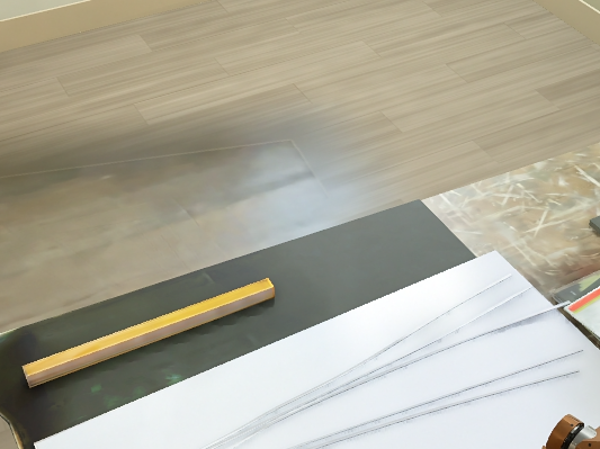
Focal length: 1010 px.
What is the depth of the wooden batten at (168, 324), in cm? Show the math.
Actual span ≈ 41.5 cm
Endpoints: (26, 376), (273, 287)
Span in pixels = √((273 - 26)² + (376 - 287)²) = 263 px
Distance from the camera = focal length × actual span / span in pixels = 1010 × 41.5 / 263 = 159.4 cm
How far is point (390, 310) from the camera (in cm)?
168.1
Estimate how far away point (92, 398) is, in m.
1.539
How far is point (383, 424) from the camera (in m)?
1.492
